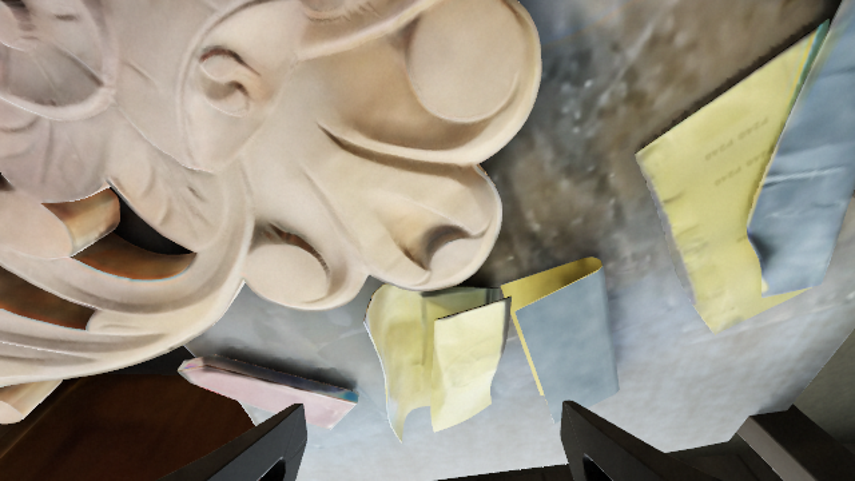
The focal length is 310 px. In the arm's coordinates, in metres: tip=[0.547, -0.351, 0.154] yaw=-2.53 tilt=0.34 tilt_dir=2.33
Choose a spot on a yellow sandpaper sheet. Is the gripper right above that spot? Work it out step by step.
Yellow sandpaper sheet: at (698, 218)
Where the gripper would land: (423, 271)
Offset right in the picture ~ 0.135 m
Offset up in the picture ~ 0.027 m
Picture right, in the arm's axes = (cos(yaw), sin(yaw)) = (cos(-2.53), sin(-2.53)) = (-0.819, -0.574)
Picture up, in the arm's axes = (-sin(yaw), cos(yaw)) = (0.574, -0.819)
Move = offset right * picture right + offset up * picture up = 0.135 * (-0.819, -0.574) + 0.027 * (0.574, -0.819) = (-0.095, -0.100) m
New position = tip + move = (0.547, -0.351) + (-0.095, -0.100) = (0.452, -0.451) m
Distance to move = sqrt((-0.095)**2 + (-0.100)**2) = 0.138 m
Lined up (within 0.02 m)? 0.138 >= 0.02, so no
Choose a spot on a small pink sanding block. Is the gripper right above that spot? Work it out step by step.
Small pink sanding block: at (245, 376)
Where the gripper would land: (423, 271)
Offset right in the picture ~ -0.109 m
Offset up in the picture ~ -0.064 m
Picture right, in the arm's axes = (cos(yaw), sin(yaw)) = (cos(-2.53), sin(-2.53)) = (-0.819, -0.574)
Picture up, in the arm's axes = (-sin(yaw), cos(yaw)) = (0.574, -0.819)
Move = offset right * picture right + offset up * picture up = -0.109 * (-0.819, -0.574) + (-0.064) * (0.574, -0.819) = (0.053, 0.115) m
New position = tip + move = (0.547, -0.351) + (0.053, 0.115) = (0.600, -0.236) m
Distance to move = sqrt(0.053**2 + 0.115**2) = 0.127 m
Lined up (within 0.02 m)? 0.127 >= 0.02, so no
